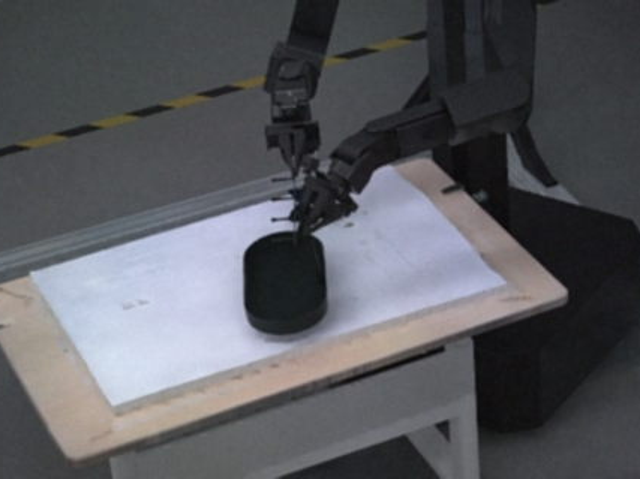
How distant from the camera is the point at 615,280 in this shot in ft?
15.803

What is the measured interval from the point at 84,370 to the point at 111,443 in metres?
0.234

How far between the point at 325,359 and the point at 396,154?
42.0cm

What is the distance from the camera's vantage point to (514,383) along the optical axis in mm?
4608

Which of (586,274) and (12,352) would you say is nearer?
(12,352)

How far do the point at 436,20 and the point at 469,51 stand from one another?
0.318 ft

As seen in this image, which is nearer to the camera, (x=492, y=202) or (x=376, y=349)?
(x=376, y=349)

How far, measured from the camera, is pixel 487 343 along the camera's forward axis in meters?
4.604

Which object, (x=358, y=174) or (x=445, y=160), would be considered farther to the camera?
(x=445, y=160)

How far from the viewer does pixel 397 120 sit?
13.265 feet

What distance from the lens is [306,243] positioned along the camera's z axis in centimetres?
401.5

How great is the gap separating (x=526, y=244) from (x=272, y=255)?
93.3cm

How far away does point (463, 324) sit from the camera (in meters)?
4.020

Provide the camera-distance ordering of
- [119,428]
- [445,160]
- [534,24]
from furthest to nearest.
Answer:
[445,160]
[534,24]
[119,428]

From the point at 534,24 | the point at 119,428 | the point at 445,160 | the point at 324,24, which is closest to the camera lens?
the point at 119,428

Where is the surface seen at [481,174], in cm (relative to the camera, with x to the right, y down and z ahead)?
(35.1, -14.1, 469.7)

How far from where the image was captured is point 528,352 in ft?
14.998

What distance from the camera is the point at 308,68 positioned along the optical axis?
4.293 m

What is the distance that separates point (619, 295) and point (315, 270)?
1061 mm

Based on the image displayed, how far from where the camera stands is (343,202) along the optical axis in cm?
402.3

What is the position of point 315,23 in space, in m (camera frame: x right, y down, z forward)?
(-0.009, -0.445, 4.450)

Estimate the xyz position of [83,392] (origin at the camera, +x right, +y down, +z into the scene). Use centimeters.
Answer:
(-43.0, 27.9, 393.0)

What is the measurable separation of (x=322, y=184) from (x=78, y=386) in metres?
0.581
